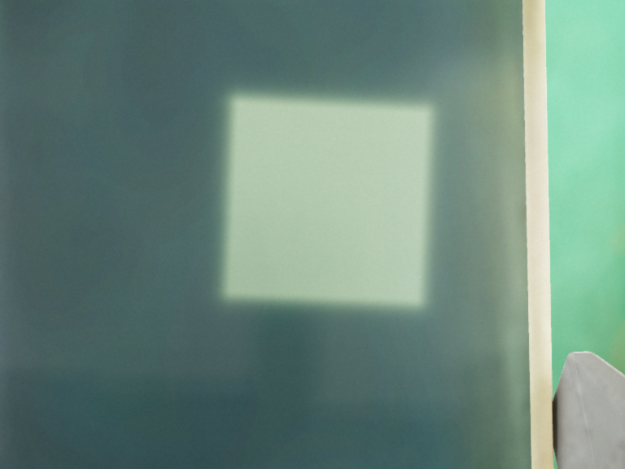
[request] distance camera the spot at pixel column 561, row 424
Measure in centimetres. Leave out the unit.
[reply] 8.8
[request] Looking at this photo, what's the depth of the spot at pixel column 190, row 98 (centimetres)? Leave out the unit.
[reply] 8.8
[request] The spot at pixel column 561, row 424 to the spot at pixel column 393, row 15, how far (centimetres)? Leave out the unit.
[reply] 6.0
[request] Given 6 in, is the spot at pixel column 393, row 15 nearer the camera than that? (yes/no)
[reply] yes
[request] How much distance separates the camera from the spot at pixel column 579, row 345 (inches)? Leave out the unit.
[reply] 7.7
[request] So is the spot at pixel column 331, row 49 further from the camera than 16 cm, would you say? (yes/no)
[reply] no
